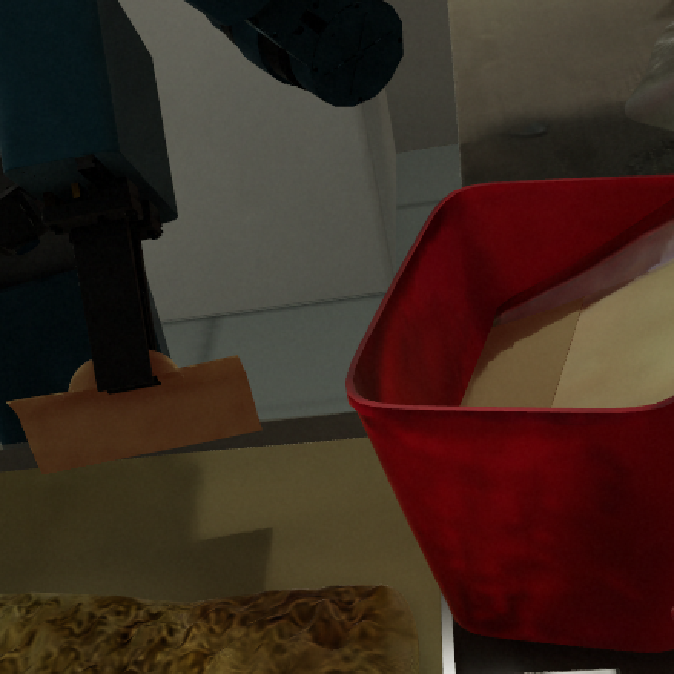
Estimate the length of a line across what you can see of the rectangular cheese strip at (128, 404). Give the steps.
Physical size ≈ 10.2 cm
Edges: (21, 426), (248, 380)
Size in the image = √((248 − 21)² + (426 − 380)²) = 232 px
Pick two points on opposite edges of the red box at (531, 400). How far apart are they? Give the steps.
Physical size ≈ 18.9 cm
Edges: (516, 640), (545, 179)
Size in the image = √((545 − 516)² + (640 − 179)²) = 462 px
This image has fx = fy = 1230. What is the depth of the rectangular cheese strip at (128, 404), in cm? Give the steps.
Distance from the camera = focal length × physical size / size in the image = 1230 × 10.2 / 232 = 54.1 cm
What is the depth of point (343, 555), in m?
0.516
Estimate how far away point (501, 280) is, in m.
0.540
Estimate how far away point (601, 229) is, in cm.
51.3
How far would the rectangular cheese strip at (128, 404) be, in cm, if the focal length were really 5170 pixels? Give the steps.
Distance from the camera = focal length × physical size / size in the image = 5170 × 10.2 / 232 = 227.3 cm
